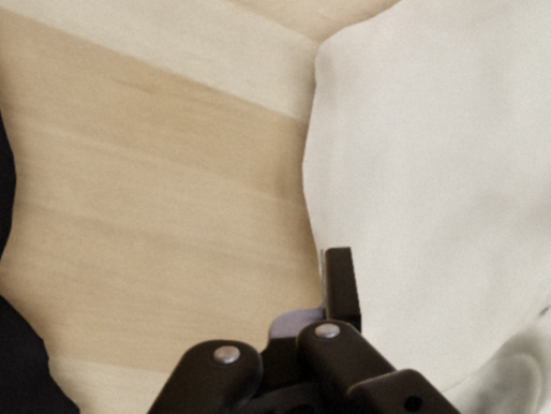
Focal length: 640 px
[request] Work out where to send the fingers, relative to themselves, to reach pixel (x=408, y=321).
[reply] left by 0.0 cm, down by 5.4 cm, forward by 6.1 cm
[request] To center the gripper on pixel (x=161, y=380), go left or right?
[reply] left
[request] How far into the scene is pixel (x=161, y=380), counting from the camera?
[reply] 24.1 cm
[request] Teleop check: in the wrist view, should I jog up or down to line up with pixel (x=161, y=380), and how far?
[reply] down by 7.0 cm
